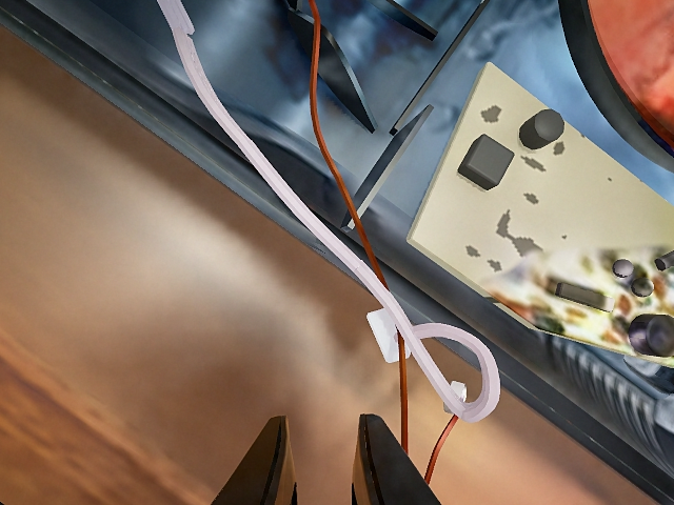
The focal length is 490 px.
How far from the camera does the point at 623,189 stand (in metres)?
0.16

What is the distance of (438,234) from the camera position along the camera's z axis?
0.15 metres

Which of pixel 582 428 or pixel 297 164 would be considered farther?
pixel 297 164

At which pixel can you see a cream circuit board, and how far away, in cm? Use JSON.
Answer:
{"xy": [520, 173], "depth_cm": 15.6}

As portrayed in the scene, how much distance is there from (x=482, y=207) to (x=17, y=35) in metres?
0.13

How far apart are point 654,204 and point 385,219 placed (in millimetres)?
89

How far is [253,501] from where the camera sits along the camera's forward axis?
66 mm

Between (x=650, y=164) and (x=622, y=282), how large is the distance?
48 millimetres

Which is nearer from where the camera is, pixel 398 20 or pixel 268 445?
pixel 268 445

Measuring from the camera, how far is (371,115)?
0.492ft

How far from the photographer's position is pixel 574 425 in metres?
0.12

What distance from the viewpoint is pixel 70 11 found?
13.3cm

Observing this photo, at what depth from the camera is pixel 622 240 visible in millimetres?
159

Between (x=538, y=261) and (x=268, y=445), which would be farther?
(x=538, y=261)

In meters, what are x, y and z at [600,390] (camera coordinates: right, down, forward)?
(0.085, 0.045, 0.160)

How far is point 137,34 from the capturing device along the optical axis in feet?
0.45

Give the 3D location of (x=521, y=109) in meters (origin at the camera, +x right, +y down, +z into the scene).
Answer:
(0.059, -0.046, 0.158)

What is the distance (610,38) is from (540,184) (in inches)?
1.81
